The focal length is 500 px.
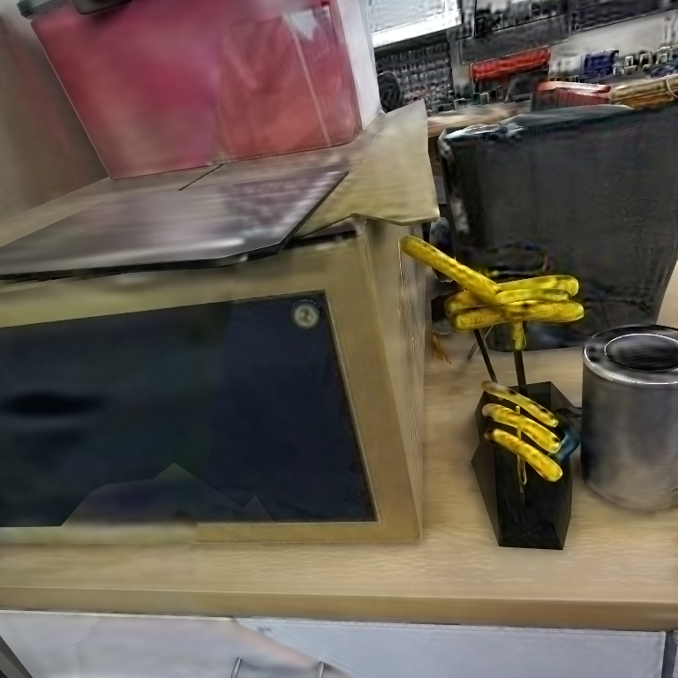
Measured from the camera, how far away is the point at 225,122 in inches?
30.32

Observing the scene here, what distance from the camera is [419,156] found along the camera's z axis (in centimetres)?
49.4

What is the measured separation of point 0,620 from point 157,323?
48.9 centimetres

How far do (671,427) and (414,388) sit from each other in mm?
250

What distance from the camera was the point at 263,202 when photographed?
18.23 inches

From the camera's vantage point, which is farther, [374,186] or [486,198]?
[486,198]

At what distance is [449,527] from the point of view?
0.512 meters

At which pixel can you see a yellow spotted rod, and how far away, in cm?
(536, 308), 48.6 cm

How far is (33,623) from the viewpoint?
0.603 metres

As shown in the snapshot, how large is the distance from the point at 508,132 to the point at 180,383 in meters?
0.513

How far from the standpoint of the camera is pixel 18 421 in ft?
1.660

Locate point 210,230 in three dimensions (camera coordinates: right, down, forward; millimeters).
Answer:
(-105, -88, 406)

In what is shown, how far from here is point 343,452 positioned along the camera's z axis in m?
0.452

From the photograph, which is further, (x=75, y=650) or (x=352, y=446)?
(x=75, y=650)

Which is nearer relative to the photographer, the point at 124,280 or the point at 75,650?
the point at 124,280

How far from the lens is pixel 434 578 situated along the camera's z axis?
1.530ft

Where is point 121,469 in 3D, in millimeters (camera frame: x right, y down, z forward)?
(-225, 135, 516)

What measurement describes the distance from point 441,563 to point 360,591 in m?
0.082
